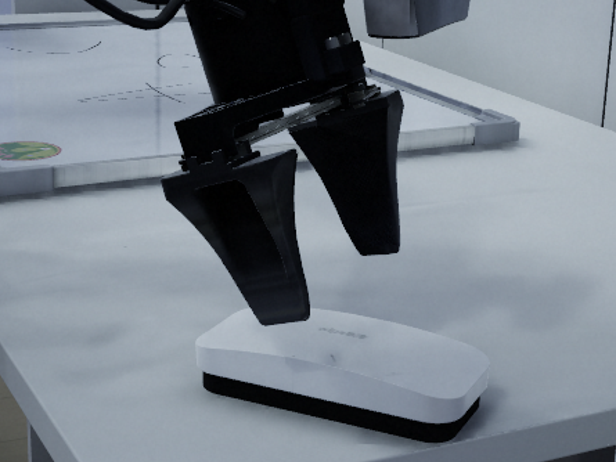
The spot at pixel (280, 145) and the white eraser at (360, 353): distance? 41.4 cm
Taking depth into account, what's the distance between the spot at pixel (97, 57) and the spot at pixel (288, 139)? 36.3 cm
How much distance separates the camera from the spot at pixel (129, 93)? 114.1 cm
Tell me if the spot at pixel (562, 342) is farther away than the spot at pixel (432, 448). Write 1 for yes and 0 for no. 1
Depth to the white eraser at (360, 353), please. 57.1 cm
